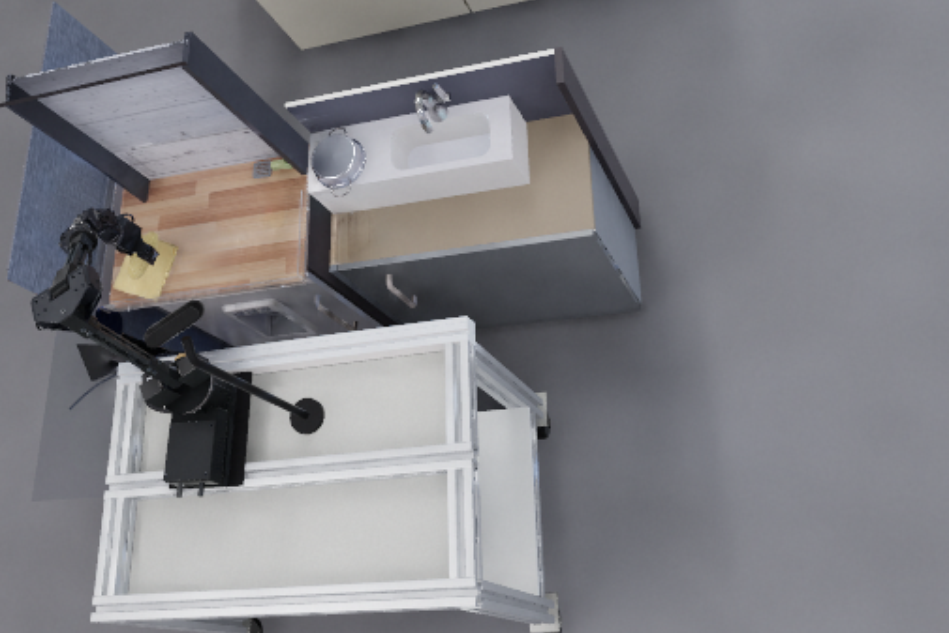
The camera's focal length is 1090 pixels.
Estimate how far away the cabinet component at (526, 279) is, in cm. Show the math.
True size: about 47.2 cm
Edges: (372, 297), (617, 269)
Size in the image = sqrt((617 - 372)^2 + (297 - 269)^2) = 247 px
Distance from the camera = focal length * true size / size in the image = 1090 * 47.2 / 247 = 208.3 cm
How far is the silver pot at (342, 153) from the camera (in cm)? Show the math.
True size: about 9.6 cm
Edges: (319, 181), (358, 143)
Size in the image = sqrt((358 - 319)^2 + (181 - 143)^2) = 54 px
Distance from the camera = focal length * true size / size in the image = 1090 * 9.6 / 54 = 193.8 cm
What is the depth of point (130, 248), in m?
1.901
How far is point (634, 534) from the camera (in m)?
2.024
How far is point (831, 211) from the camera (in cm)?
211.8
